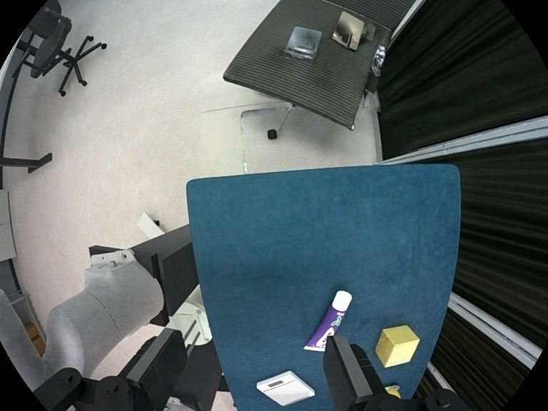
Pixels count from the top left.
Which has more distance from the camera: the white kitchen scale at (297, 390) or the clear box at (305, 43)?
The clear box

Tell me: the point at (379, 340) or the yellow block at (394, 352), which is nearer the camera?
The yellow block at (394, 352)

How far is the point at (315, 28) from where the picture was taken? [centimeters]
Approx. 58.8 cm

